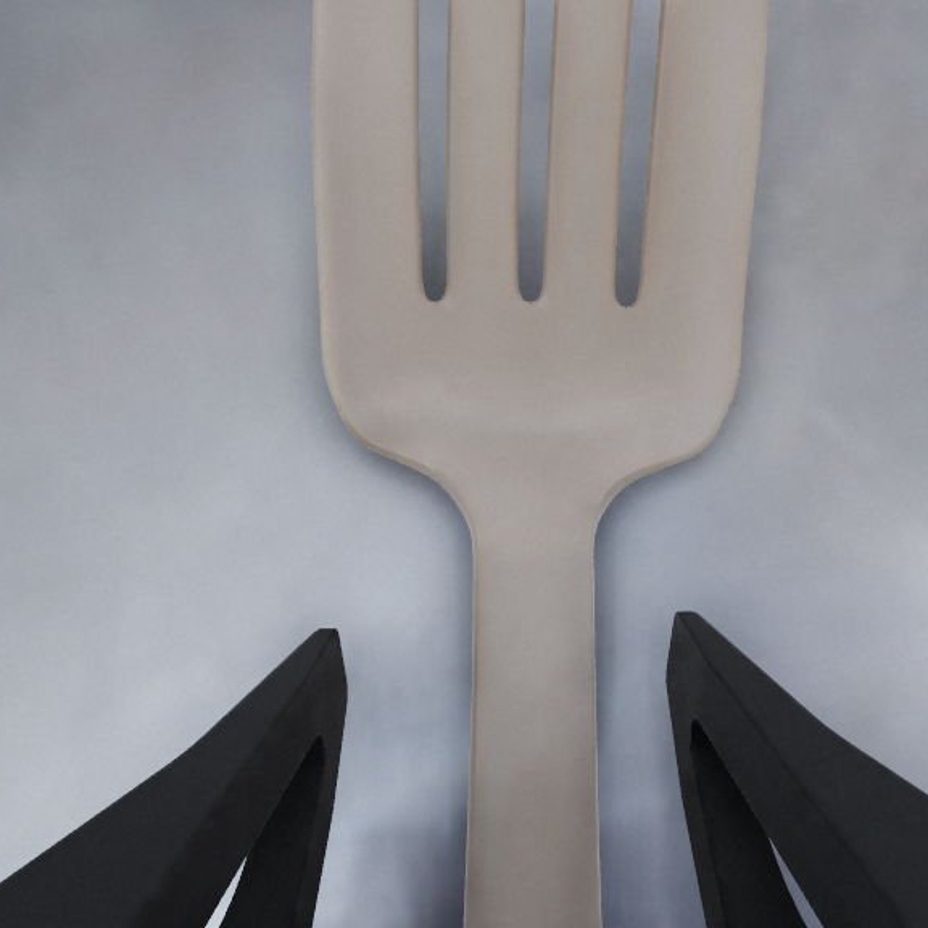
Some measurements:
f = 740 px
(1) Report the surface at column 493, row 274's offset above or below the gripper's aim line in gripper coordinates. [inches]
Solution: Up 1.7 in.
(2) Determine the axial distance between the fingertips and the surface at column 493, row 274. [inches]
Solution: 1.9 in.
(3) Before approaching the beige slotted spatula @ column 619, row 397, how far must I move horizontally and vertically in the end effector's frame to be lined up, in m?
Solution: Right 0.021 m, up 0.022 m.
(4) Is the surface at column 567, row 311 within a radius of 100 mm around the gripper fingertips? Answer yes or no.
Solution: Yes.
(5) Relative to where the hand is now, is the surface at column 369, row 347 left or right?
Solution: Left.
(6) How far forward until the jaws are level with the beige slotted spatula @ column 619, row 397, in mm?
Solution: 42 mm.
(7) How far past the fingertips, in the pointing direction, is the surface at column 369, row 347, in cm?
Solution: 4.5 cm.
